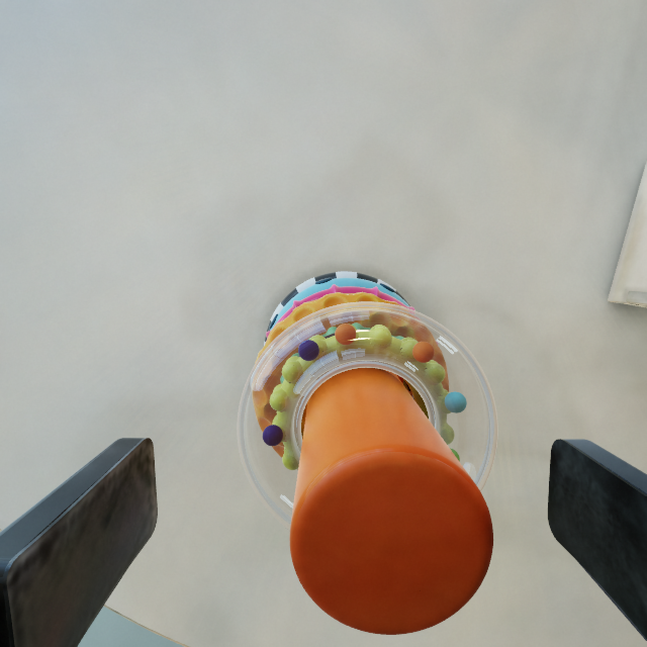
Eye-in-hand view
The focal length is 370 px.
Which of pixel column 536, row 12 and the clear ring at column 433, row 351 is at the front, depth-wise? Format: JSON
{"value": "clear ring at column 433, row 351"}
depth from camera for pixel column 473, row 187
Report lengths in millimetres. Format: JSON
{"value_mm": 246}
Tell me the distance from the viewpoint to pixel column 626, row 261. Report lengths in millimetres. Format: JSON
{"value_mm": 245}
what depth is pixel column 619, row 70 at
Report lengths in millimetres. Format: JSON
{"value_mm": 236}
Let me know the depth of pixel column 430, row 230. Report lengths in millimetres. Format: JSON
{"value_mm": 250}
